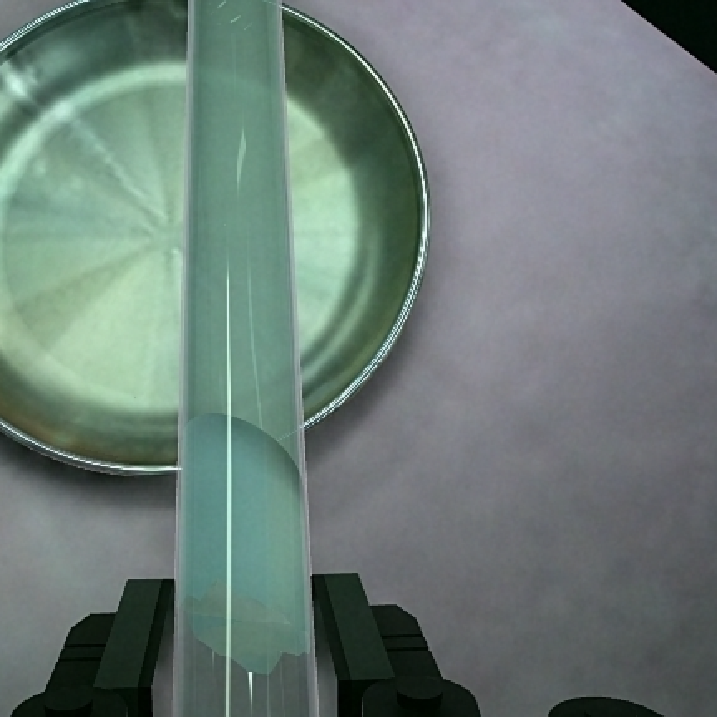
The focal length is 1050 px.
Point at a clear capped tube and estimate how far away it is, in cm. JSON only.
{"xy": [258, 395], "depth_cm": 16.2}
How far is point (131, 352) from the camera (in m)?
0.278
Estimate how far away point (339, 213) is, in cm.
28.7
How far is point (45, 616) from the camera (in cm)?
26.1
